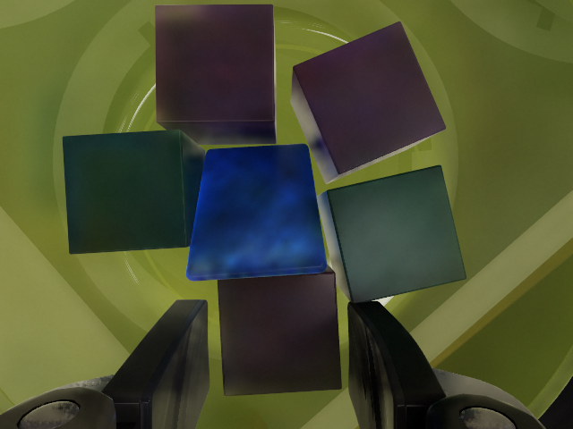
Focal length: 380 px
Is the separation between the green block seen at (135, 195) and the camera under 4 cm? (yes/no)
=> No
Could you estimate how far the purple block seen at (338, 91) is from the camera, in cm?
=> Approximately 8.0 cm
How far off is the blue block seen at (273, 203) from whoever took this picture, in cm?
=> Approximately 8.6 cm
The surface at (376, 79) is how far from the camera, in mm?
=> Approximately 80 mm
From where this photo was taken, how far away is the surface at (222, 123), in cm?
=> Approximately 8.1 cm
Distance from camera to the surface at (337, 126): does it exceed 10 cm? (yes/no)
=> No
